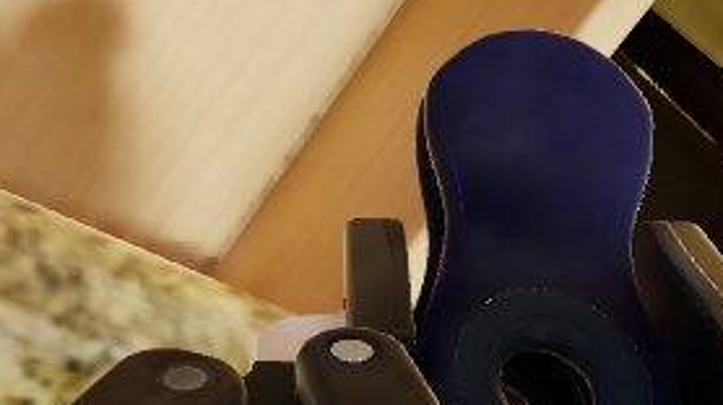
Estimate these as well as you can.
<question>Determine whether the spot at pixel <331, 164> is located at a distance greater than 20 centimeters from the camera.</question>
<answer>Yes.</answer>
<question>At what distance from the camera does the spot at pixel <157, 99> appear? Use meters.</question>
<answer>0.383 meters.</answer>
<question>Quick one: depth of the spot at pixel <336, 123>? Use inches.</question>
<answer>15.4 inches.</answer>
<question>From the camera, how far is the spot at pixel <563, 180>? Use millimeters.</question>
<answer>164 millimeters.</answer>
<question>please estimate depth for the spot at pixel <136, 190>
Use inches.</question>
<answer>15.7 inches.</answer>
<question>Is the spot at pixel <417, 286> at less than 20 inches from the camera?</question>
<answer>Yes.</answer>
